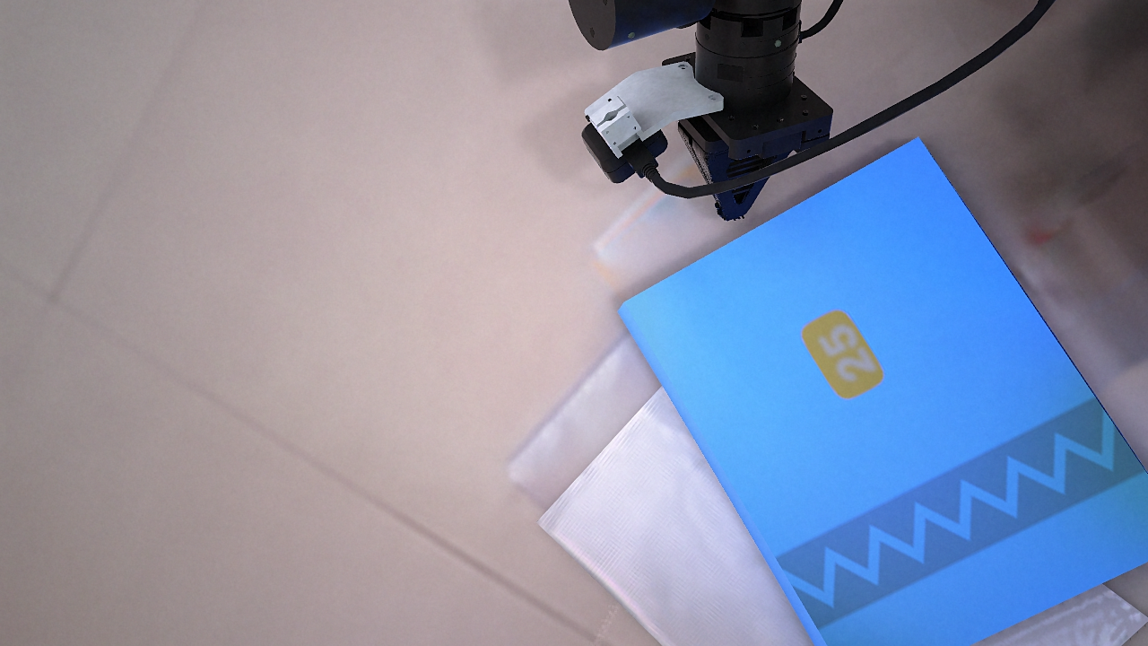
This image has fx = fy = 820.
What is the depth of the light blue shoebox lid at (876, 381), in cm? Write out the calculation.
True size ~ 29.5 cm
Edges: (778, 215), (1018, 622)
Apparent size = sqrt((1018 - 778)**2 + (622 - 215)**2) = 472 px
Depth = focal length * true size / apparent size = 820 * 29.5 / 472 = 51.2 cm
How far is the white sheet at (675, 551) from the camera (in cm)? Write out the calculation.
True size ~ 10.8 cm
Edges: (608, 592), (738, 515)
Apparent size = sqrt((738 - 608)**2 + (592 - 515)**2) = 151 px
Depth = focal length * true size / apparent size = 820 * 10.8 / 151 = 58.6 cm
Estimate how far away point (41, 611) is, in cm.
67.5
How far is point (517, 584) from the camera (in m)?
0.601
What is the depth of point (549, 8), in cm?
62.2
